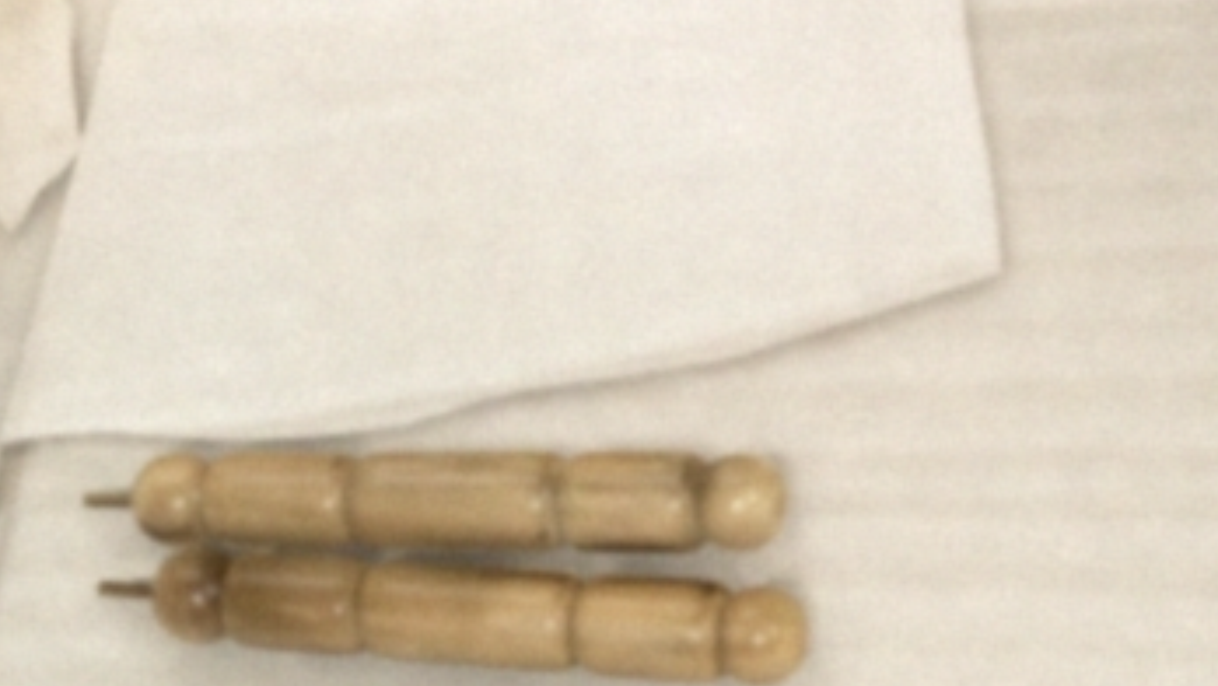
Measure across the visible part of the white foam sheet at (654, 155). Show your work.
True span ≈ 47.6 cm
Edge pixels: (60, 221), (979, 119)
Apparent span = √((979 - 60)² + (221 - 119)²) = 925 px
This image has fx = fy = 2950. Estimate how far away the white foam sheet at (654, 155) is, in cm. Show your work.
Distance from the camera = focal length · true span / apparent span = 2950 · 47.6 / 925 = 151.8 cm
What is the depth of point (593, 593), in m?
1.332
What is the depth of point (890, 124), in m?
1.394
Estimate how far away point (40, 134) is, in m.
1.586
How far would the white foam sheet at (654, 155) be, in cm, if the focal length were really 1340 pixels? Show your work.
Distance from the camera = focal length · true span / apparent span = 1340 · 47.6 / 925 = 69.0 cm
